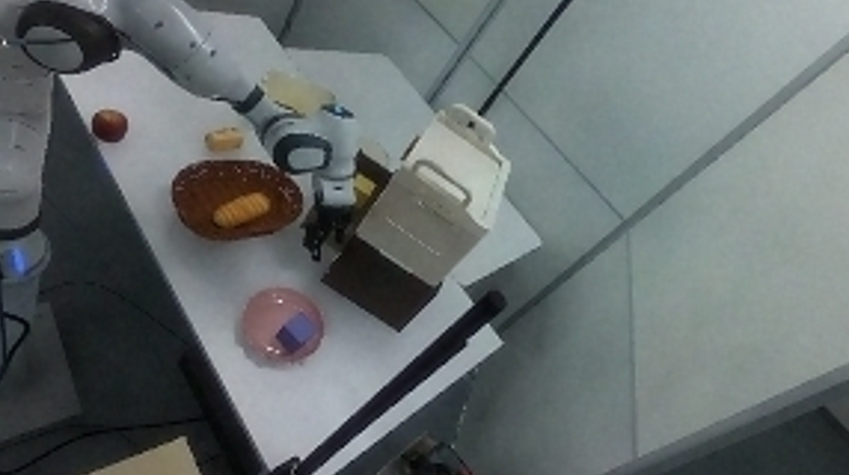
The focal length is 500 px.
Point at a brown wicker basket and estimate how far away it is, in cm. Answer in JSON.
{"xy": [218, 191], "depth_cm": 136.3}
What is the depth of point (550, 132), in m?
2.038
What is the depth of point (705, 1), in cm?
162.1
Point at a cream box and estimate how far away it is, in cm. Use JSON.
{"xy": [461, 212], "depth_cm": 111.3}
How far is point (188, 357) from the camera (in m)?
1.701
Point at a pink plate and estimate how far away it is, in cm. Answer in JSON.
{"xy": [259, 307], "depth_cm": 120.4}
